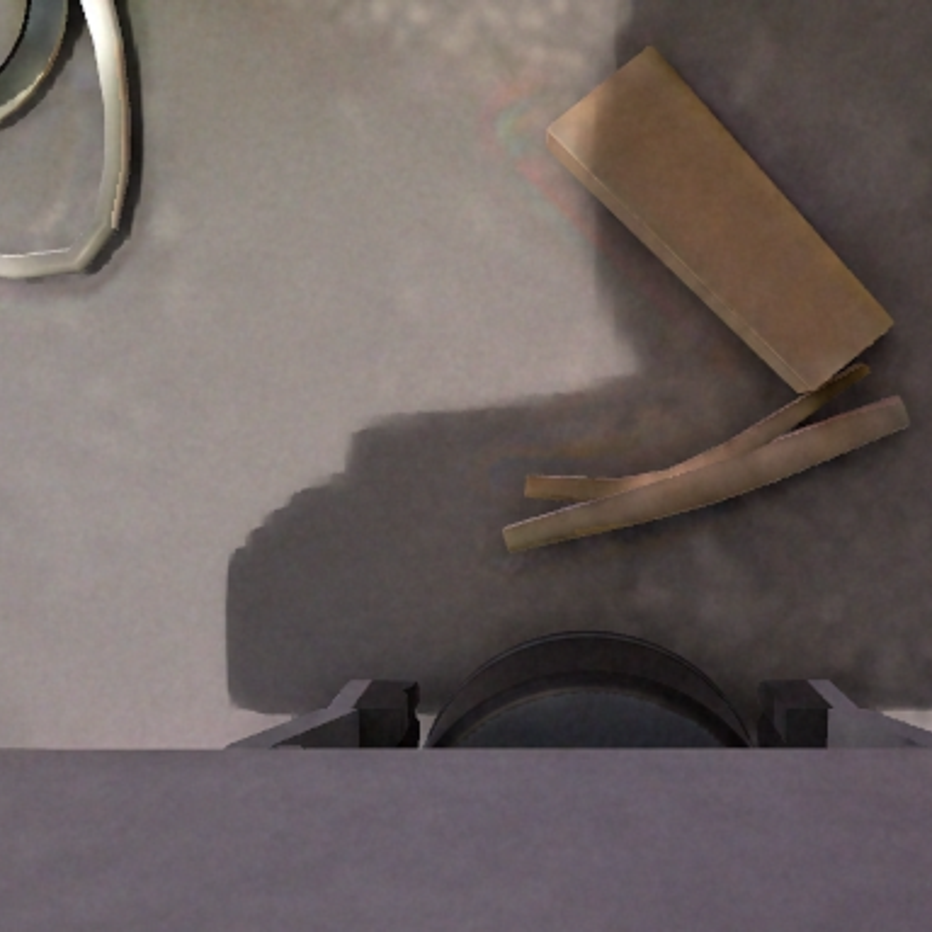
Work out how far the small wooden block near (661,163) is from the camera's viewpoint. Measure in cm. 13.9
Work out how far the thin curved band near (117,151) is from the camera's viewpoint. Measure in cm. 14.4
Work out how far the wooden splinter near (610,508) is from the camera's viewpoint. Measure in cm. 14.7
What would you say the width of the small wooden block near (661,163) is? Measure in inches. 1.1
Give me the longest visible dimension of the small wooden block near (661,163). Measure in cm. 8.1
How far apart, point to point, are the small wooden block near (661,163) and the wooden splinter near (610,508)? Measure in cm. 7.6
